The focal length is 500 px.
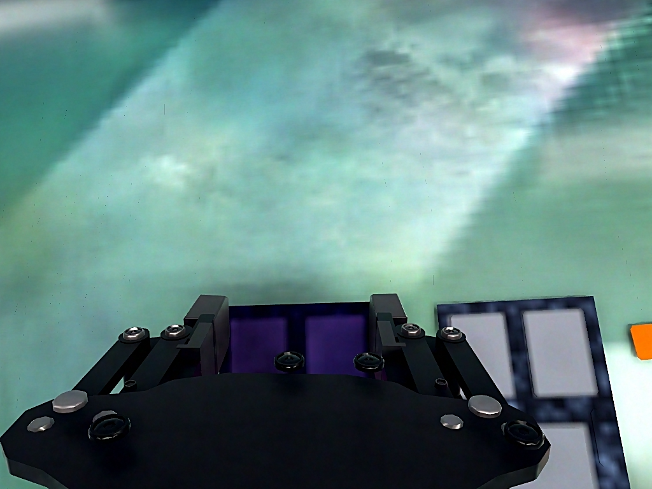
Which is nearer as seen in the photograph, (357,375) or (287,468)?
(287,468)

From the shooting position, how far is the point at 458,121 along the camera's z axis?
0.19 m

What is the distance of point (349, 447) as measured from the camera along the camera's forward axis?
3.18 inches

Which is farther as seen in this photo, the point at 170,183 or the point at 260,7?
the point at 260,7

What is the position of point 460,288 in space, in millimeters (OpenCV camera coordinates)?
(47, 15, 175)

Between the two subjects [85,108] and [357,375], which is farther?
[85,108]

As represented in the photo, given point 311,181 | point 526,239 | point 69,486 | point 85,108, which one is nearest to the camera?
point 69,486

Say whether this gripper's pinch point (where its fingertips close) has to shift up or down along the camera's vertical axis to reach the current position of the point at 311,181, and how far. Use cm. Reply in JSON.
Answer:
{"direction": "up", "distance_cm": 4.8}

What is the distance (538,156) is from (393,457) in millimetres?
142

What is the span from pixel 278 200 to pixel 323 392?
11.3 cm

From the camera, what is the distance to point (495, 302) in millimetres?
169

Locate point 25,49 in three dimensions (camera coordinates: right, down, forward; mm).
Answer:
(-147, -95, 245)

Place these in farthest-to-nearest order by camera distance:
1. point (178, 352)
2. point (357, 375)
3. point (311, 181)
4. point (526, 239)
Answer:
point (311, 181) > point (526, 239) > point (357, 375) > point (178, 352)

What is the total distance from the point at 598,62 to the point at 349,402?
172 millimetres

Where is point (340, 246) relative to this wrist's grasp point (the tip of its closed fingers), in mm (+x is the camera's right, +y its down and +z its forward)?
(14, -22, 31)

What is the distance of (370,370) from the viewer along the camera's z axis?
95 mm

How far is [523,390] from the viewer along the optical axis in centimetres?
15.9

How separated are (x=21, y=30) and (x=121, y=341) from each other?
210 millimetres

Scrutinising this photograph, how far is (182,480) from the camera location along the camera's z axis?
0.07m

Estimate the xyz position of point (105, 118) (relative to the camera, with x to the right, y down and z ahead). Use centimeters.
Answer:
(-9.8, -5.6, 22.4)

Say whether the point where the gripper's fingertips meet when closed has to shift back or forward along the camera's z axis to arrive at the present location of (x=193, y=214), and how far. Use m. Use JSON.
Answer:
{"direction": "forward", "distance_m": 0.046}

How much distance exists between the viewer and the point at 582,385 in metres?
0.16

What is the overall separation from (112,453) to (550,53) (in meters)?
0.20

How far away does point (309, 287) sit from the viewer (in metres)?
0.18

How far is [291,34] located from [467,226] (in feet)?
0.38

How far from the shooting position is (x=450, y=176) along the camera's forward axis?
0.617 feet

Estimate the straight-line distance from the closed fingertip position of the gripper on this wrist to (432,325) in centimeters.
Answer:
4.8
